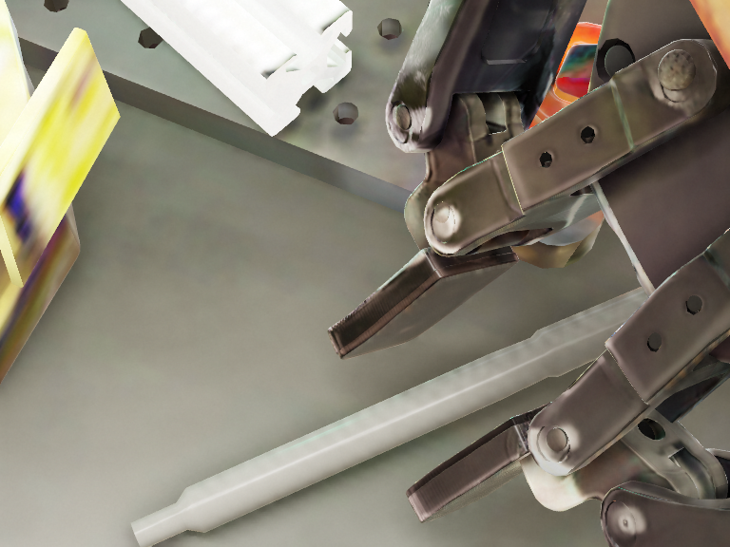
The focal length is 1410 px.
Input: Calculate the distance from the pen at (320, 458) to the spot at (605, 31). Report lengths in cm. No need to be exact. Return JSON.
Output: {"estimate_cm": 11}
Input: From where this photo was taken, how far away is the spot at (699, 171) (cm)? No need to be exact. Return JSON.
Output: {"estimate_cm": 22}
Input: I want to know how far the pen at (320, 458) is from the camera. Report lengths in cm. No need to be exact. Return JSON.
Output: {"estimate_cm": 29}
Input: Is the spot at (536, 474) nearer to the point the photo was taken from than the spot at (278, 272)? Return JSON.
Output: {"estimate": true}
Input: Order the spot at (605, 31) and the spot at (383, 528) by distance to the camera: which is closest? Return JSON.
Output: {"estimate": "spot at (605, 31)"}
